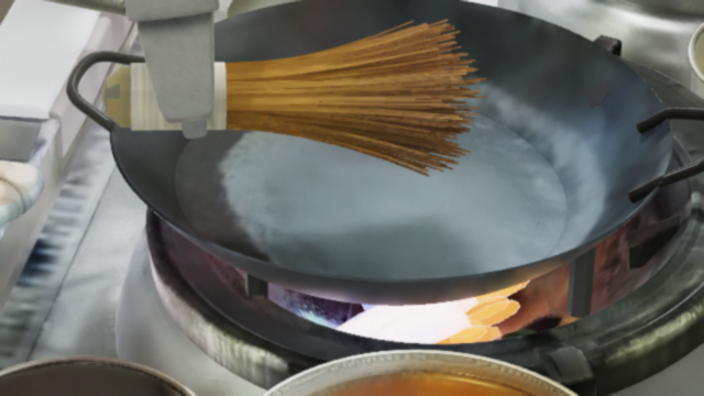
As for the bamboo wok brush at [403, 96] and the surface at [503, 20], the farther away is the surface at [503, 20].
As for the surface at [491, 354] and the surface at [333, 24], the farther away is the surface at [333, 24].
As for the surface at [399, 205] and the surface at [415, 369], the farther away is the surface at [399, 205].
